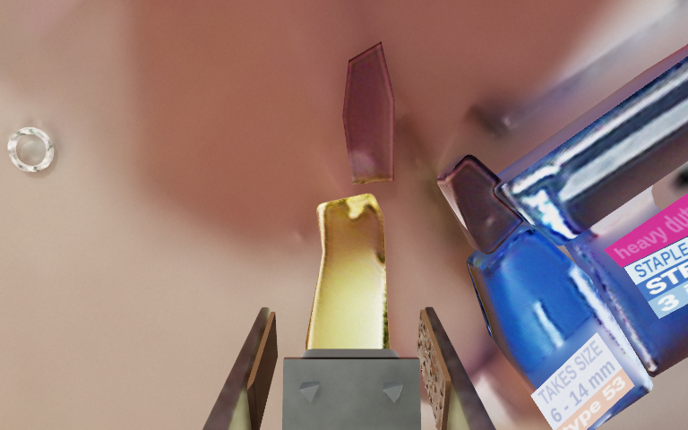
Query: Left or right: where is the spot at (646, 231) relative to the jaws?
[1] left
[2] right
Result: [2] right
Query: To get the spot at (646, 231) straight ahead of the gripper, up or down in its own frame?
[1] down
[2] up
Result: [2] up
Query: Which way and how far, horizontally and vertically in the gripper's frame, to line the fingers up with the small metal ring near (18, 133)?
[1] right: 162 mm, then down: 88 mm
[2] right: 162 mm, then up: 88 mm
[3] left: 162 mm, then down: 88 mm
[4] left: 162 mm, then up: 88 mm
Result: [4] left: 162 mm, then up: 88 mm
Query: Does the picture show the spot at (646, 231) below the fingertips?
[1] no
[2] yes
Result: [1] no
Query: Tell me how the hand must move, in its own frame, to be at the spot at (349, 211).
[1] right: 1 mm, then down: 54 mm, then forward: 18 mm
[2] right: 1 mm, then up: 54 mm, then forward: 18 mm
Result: [2] right: 1 mm, then up: 54 mm, then forward: 18 mm
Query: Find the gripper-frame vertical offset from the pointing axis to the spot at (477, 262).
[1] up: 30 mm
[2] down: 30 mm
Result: [1] up: 30 mm
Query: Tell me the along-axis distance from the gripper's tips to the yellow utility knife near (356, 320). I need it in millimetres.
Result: 7 mm
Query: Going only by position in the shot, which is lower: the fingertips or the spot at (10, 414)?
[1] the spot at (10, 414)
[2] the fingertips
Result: [1] the spot at (10, 414)
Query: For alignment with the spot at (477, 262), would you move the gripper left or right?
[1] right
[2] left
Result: [1] right
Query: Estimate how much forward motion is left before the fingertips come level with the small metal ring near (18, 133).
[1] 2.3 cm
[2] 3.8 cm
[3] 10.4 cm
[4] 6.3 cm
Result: [2] 3.8 cm
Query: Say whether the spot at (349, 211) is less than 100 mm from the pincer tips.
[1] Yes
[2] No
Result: [1] Yes
